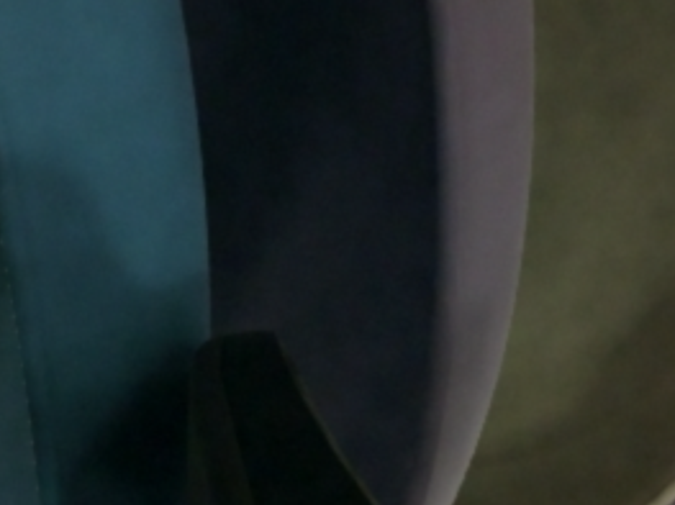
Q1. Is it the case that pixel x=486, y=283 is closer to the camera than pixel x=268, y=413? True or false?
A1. false

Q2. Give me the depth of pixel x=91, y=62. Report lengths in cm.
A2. 6.4 centimeters

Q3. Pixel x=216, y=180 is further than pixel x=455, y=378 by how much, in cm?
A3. 5.9 centimeters

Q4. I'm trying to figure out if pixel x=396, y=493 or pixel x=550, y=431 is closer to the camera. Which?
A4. pixel x=396, y=493

